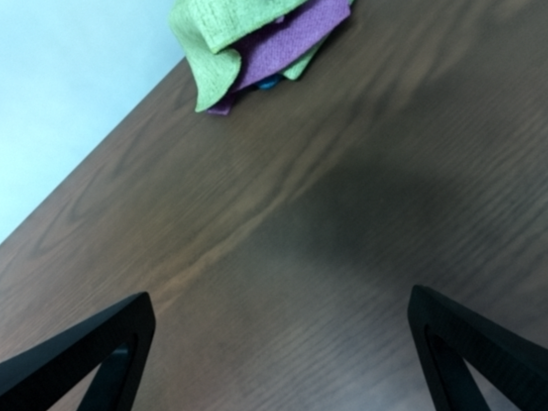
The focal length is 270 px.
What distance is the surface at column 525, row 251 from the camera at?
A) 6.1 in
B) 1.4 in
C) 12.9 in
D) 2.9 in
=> A) 6.1 in
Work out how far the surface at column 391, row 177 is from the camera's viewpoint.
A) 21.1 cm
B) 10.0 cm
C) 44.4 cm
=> A) 21.1 cm
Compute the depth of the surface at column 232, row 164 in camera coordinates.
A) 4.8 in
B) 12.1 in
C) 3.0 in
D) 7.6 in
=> B) 12.1 in
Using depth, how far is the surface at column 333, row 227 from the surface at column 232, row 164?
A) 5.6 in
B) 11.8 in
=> A) 5.6 in
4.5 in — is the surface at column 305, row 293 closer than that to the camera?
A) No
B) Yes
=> A) No
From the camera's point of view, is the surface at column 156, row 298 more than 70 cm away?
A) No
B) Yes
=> A) No
